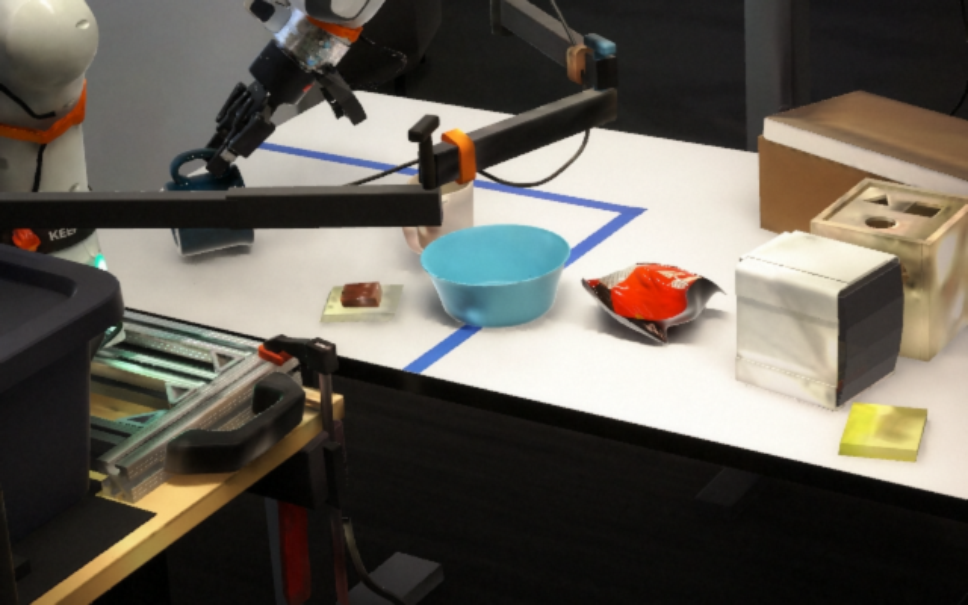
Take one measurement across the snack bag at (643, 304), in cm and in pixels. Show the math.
Actual span ≈ 8.0 cm
Opposite edges: (632, 328), (664, 264)
Apparent span = √((664 - 632)² + (328 - 264)²) = 72 px
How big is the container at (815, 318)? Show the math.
Actual span ≈ 17.9 cm
Opposite edges: (736, 301), (901, 342)
Apparent span = √((901 - 736)² + (342 - 301)²) = 170 px
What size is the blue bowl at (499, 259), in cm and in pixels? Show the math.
Actual span ≈ 15.0 cm
Opposite edges: (429, 276), (561, 276)
Apparent span = 561 - 429 = 132 px
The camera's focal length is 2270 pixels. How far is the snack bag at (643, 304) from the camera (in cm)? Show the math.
Distance from the camera = focal length · actual span / apparent span = 2270 · 8.0 / 72 = 252.2 cm
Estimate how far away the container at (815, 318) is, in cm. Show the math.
Distance from the camera = focal length · actual span / apparent span = 2270 · 17.9 / 170 = 239.0 cm
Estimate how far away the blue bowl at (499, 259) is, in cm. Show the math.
Distance from the camera = focal length · actual span / apparent span = 2270 · 15.0 / 132 = 258.0 cm
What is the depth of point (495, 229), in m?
2.70
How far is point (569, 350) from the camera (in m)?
2.53
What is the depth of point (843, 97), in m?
2.84
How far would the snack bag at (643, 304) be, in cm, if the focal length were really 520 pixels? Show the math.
Distance from the camera = focal length · actual span / apparent span = 520 · 8.0 / 72 = 57.8 cm
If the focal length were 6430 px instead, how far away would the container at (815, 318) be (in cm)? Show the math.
Distance from the camera = focal length · actual span / apparent span = 6430 · 17.9 / 170 = 677.0 cm
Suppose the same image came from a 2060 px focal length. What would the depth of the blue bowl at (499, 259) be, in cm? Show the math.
Distance from the camera = focal length · actual span / apparent span = 2060 · 15.0 / 132 = 234.1 cm
